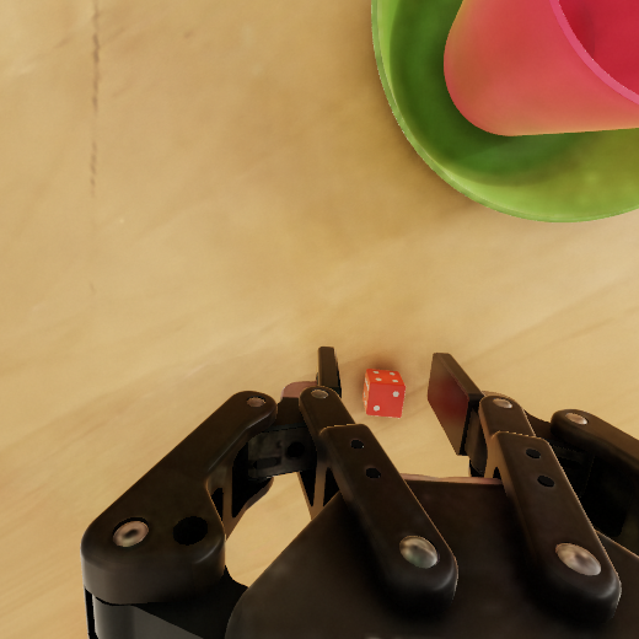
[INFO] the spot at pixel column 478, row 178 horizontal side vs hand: Right
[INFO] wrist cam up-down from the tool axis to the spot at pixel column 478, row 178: Up: 0.08 m
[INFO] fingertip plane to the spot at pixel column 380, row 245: 0.02 m
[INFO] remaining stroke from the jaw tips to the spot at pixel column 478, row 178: 0.01 m
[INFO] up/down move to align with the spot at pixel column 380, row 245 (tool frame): Up: 0.05 m
